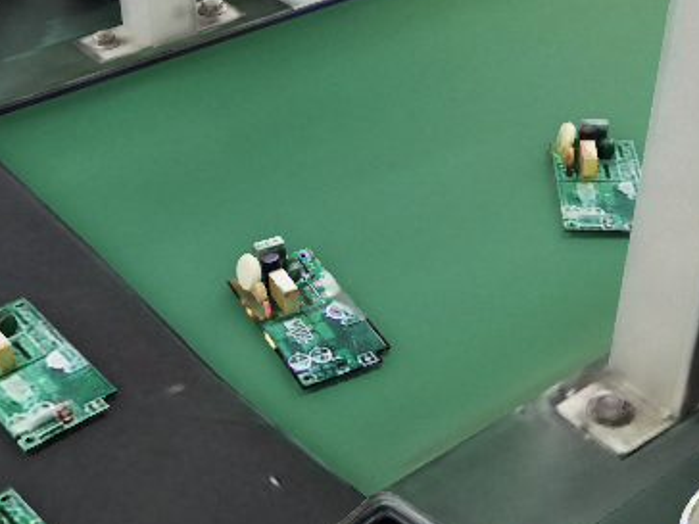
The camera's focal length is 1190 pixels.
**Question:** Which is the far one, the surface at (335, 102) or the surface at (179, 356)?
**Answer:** The surface at (335, 102)

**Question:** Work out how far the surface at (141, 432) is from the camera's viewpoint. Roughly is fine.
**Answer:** 47 centimetres

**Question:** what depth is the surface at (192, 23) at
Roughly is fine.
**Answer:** 76 centimetres

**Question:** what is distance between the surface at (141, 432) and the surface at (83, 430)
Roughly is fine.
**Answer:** 2 centimetres

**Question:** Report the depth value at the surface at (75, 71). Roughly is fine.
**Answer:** 72 centimetres

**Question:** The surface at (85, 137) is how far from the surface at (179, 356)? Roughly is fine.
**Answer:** 21 centimetres

